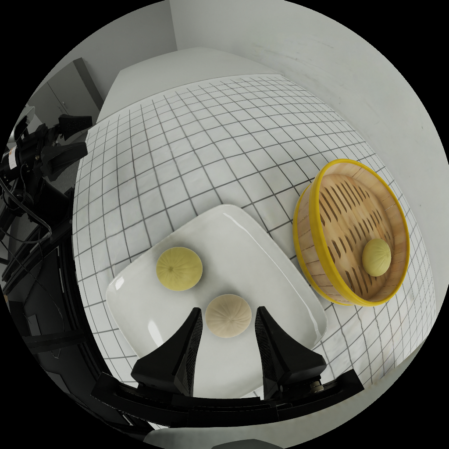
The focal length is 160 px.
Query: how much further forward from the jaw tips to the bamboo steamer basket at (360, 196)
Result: 11.7 centimetres
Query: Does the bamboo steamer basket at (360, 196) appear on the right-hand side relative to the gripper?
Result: Yes
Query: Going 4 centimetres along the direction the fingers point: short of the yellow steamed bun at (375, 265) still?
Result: No
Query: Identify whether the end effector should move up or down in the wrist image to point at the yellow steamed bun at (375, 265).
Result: Up
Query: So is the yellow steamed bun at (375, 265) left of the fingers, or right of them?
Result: Right
